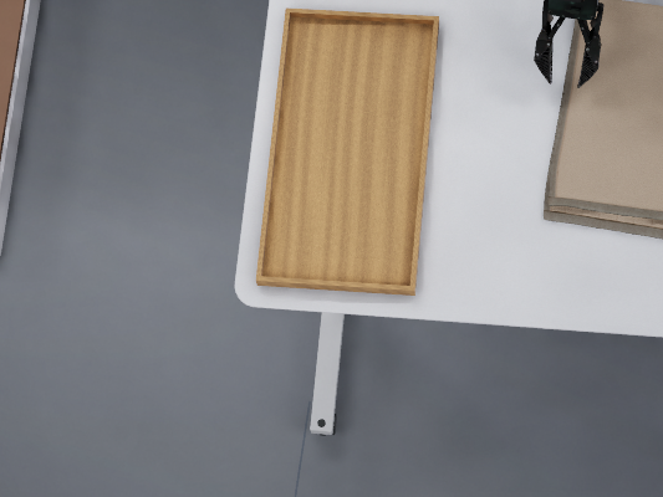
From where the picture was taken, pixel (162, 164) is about 537 centimetres away.
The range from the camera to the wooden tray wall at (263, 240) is 444 centimetres.
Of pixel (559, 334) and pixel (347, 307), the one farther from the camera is pixel (559, 334).
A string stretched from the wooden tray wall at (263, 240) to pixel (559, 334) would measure 95 centimetres.
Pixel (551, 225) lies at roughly 444 centimetres from the camera.
